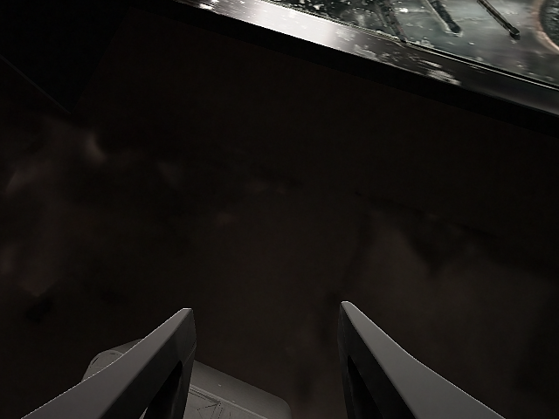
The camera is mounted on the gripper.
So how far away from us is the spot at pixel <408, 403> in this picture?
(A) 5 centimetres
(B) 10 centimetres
A

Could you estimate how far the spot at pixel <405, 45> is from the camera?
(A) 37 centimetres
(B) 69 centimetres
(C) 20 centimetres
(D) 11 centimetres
A

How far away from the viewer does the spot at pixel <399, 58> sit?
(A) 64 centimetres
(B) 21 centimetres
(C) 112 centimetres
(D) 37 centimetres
D

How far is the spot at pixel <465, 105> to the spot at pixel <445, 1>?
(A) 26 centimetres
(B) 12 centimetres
B

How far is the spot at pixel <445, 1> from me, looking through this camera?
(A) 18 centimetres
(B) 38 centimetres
B

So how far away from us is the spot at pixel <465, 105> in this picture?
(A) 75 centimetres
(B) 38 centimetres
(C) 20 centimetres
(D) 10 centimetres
B

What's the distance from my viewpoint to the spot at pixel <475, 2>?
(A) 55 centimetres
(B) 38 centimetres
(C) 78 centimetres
B

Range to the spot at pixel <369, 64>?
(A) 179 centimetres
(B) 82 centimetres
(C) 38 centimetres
C

